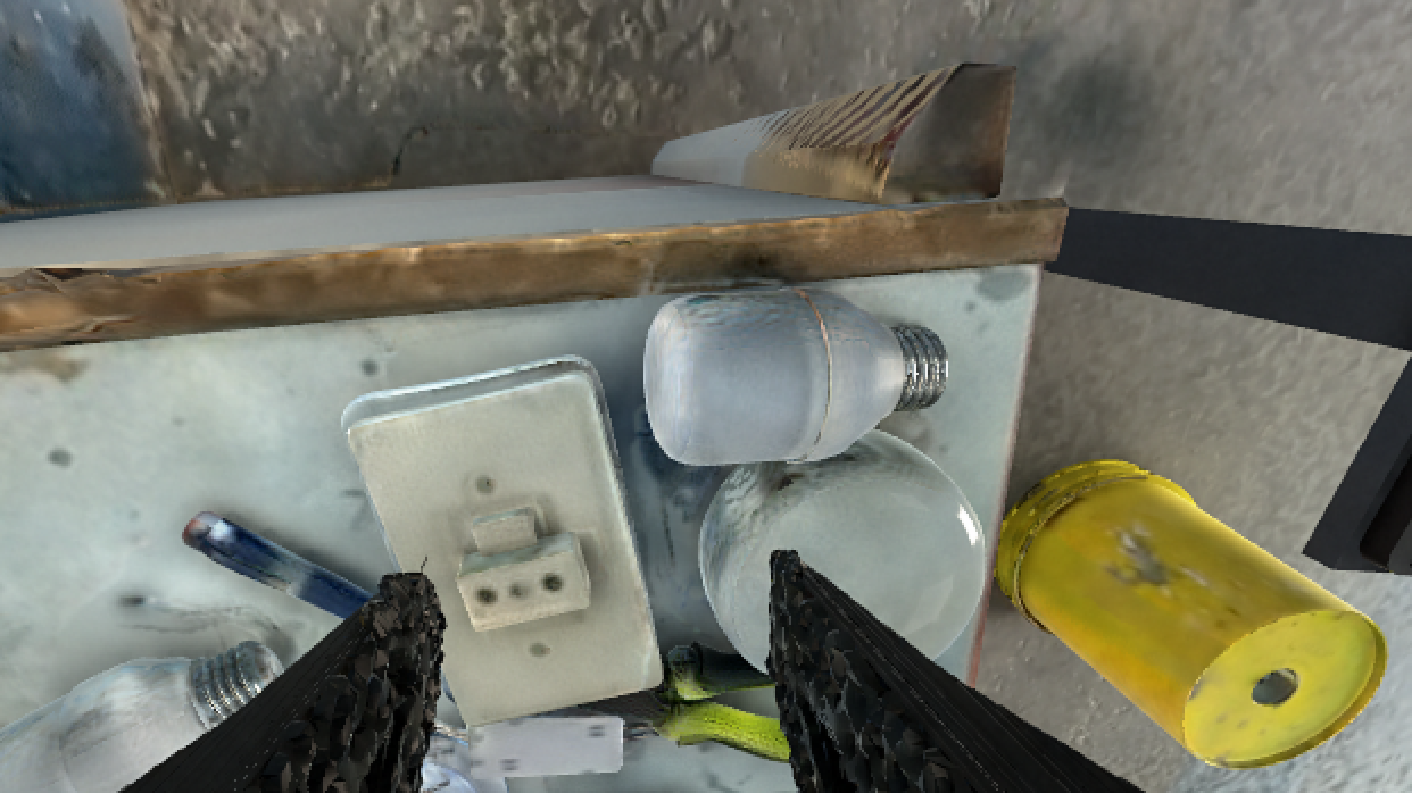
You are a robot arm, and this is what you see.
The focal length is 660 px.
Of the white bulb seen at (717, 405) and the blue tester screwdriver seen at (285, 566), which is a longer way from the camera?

the blue tester screwdriver

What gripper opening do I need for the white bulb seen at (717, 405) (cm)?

4.9 cm

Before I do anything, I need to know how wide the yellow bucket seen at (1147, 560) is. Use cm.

26.8 cm

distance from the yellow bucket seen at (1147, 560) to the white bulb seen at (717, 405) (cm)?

102.4 cm

